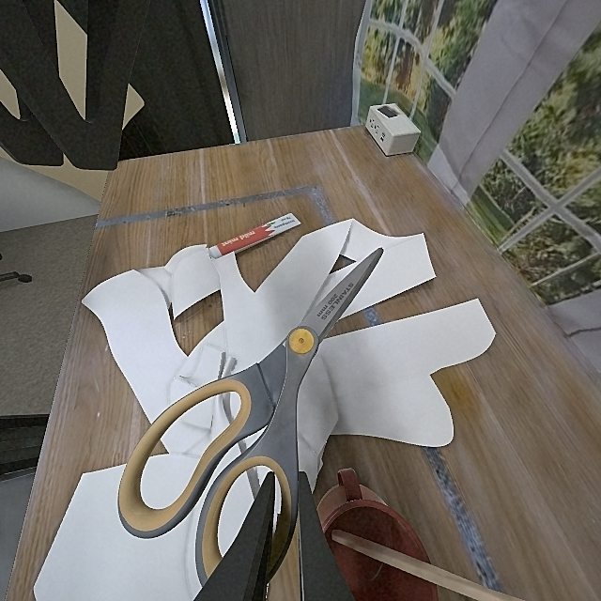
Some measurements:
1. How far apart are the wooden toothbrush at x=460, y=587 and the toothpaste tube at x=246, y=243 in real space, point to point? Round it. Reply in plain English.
About 17 inches, straight-line.
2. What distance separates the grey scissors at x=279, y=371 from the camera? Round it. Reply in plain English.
5 inches or so.
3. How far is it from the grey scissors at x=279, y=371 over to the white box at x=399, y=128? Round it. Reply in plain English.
Approximately 24 inches.
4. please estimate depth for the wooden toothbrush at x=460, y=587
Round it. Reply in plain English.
About 6 inches.
